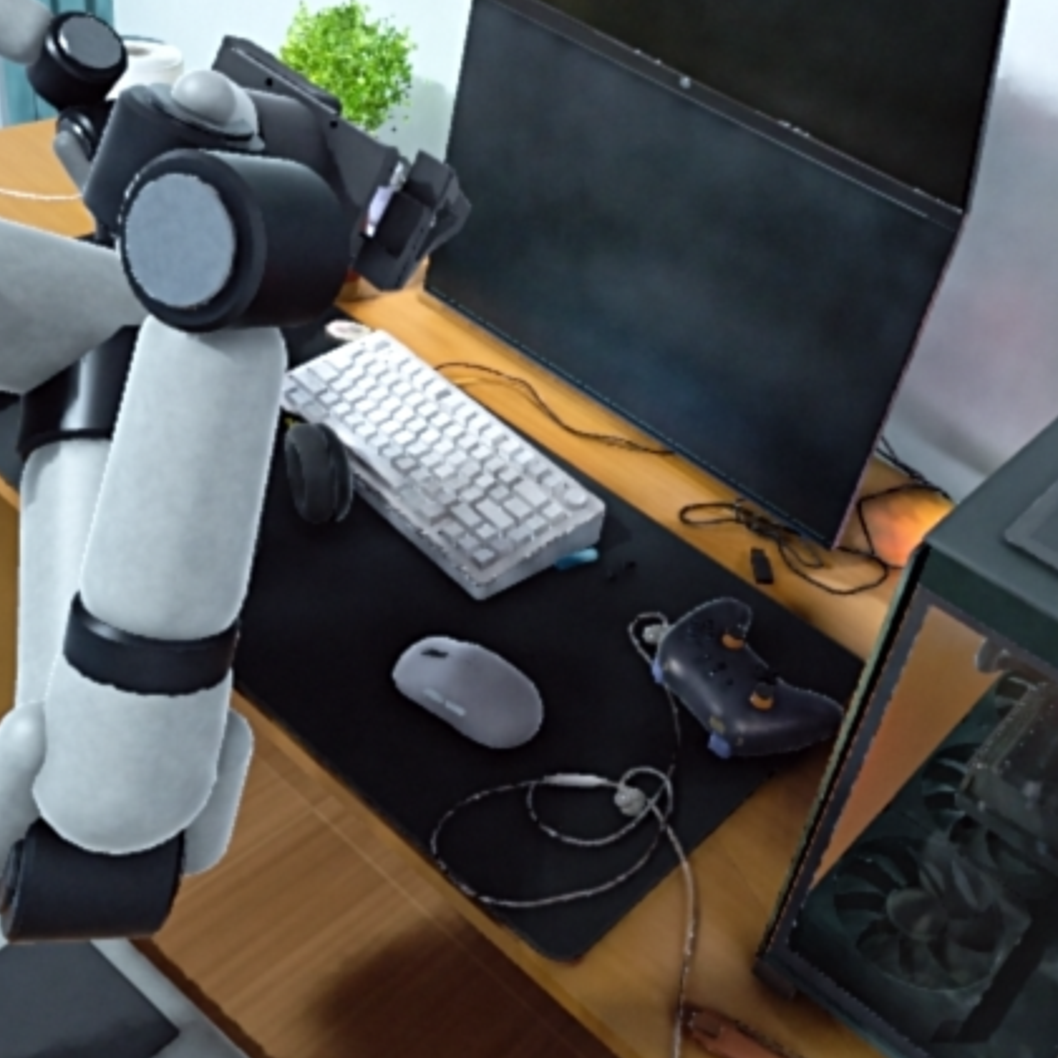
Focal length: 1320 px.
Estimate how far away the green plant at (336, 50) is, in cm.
157.3
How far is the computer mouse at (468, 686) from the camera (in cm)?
101.4
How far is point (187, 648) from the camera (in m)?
0.507
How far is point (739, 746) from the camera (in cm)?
97.7
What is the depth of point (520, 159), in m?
1.256
